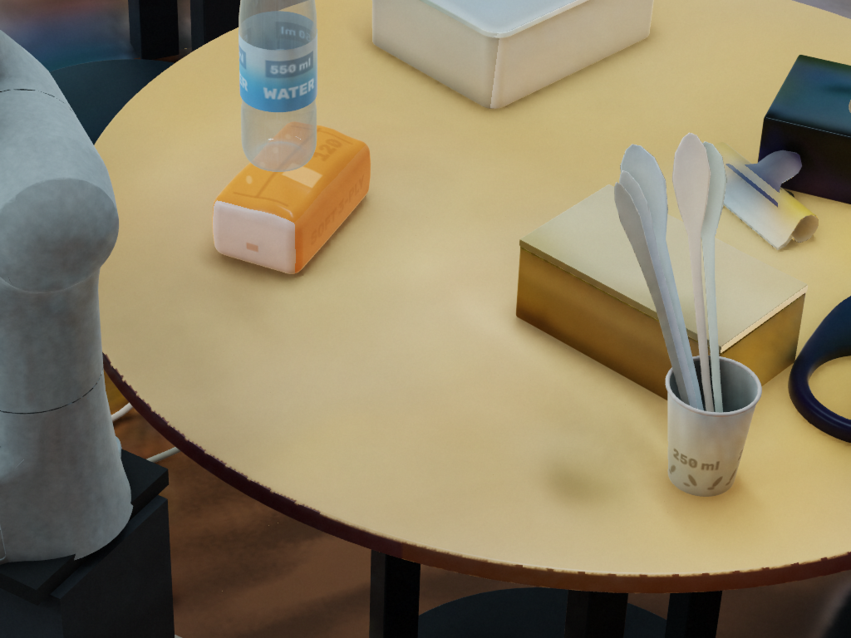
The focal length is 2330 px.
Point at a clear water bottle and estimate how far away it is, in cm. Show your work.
Position in the image: (270, 48)
Endpoints: (239, 85), (317, 85)
Apparent size = 317 − 239 = 78 px
Actual size ≈ 6.8 cm
Distance = focal length × actual size ÷ apparent size = 2330 × 6.8 ÷ 78 = 203.1 cm
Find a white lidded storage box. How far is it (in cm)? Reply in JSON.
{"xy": [432, 48], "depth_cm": 246.2}
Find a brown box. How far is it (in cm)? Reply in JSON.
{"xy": [568, 316], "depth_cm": 209.5}
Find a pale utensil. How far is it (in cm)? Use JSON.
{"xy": [651, 178], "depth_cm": 193.4}
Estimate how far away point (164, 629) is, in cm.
197.1
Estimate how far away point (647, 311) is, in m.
2.019
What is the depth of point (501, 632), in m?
2.847
